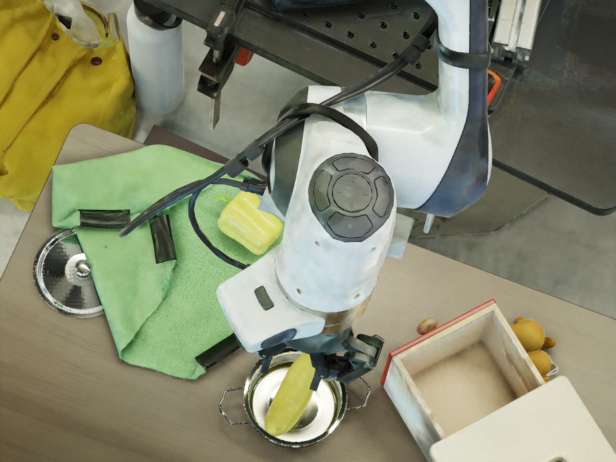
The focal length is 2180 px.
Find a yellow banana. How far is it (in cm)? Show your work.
Location: (291, 406)
Edge pixels: (278, 389), (307, 403)
Apparent size = sqrt((307 - 278)**2 + (403 - 389)**2) = 32 px
Actual size ~ 3.1 cm
Distance = focal length * actual size / apparent size = 2180 * 3.1 / 32 = 211.2 cm
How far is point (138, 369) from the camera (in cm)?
211.2
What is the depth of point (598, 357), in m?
2.14
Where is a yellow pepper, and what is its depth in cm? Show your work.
Location: (253, 234)
Edge pixels: (220, 194), (270, 244)
Apparent size = sqrt((270 - 220)**2 + (244 - 194)**2) = 71 px
Actual size ~ 7.0 cm
Distance = focal length * actual size / apparent size = 2180 * 7.0 / 71 = 214.9 cm
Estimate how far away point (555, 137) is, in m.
2.22
